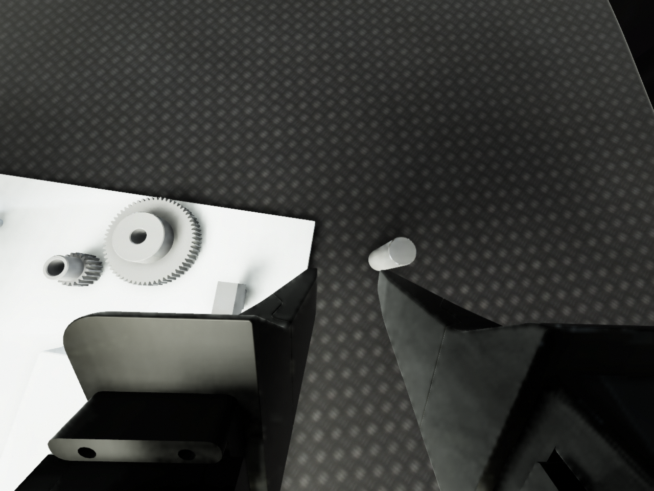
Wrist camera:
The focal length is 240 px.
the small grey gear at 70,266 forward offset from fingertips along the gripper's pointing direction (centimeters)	3.9
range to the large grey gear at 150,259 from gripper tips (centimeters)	13.2
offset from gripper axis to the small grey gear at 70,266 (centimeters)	left by 17.2 and down by 1.2
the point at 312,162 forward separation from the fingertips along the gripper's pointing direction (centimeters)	11.0
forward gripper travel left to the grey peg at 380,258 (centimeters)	3.8
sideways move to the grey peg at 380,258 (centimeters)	right by 2.4
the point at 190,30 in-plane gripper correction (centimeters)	left by 13.6 and up by 16.3
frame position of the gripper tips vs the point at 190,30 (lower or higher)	lower
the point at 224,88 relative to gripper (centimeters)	left by 9.9, up by 11.0 and forward by 14.6
